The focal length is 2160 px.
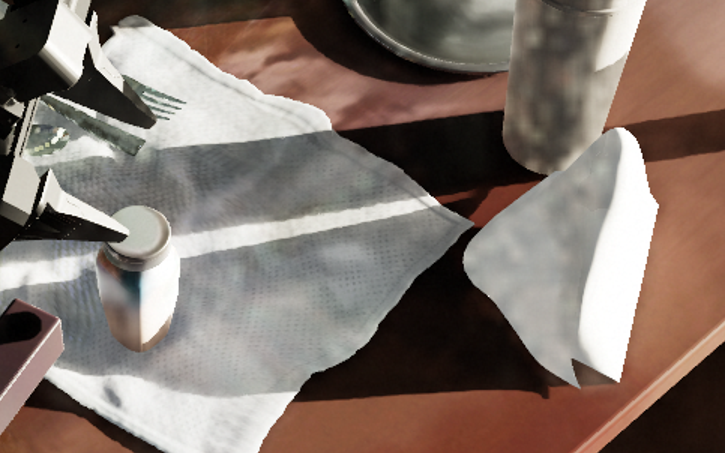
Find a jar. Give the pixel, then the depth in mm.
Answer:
(135, 308), 1340 mm

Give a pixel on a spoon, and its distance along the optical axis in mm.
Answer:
(98,128), 1501 mm

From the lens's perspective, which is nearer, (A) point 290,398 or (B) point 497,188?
(A) point 290,398

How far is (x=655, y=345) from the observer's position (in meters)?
1.427

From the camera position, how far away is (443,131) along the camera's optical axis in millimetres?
1527

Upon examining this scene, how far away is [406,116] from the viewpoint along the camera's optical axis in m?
1.534

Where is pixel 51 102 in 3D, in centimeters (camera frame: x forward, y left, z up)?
(150.9, 21.7, 8.6)

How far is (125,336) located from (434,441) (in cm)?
20.8

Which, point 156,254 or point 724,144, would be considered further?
point 724,144

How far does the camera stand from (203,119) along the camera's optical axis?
1516 mm

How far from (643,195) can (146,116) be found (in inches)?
13.06

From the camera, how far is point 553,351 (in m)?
1.406

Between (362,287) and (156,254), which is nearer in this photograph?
(156,254)

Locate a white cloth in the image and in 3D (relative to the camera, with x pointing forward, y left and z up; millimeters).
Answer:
(589, 288), at (1392, -146, -40)

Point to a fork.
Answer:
[132, 84]

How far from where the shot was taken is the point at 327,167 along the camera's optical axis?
1499 mm

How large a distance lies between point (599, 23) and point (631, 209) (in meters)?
0.125

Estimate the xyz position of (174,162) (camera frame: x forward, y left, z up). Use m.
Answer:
(1.482, 0.129, 0.044)

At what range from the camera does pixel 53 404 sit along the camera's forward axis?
1.368m

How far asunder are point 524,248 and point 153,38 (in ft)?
1.067

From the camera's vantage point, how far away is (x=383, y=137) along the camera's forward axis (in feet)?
4.988
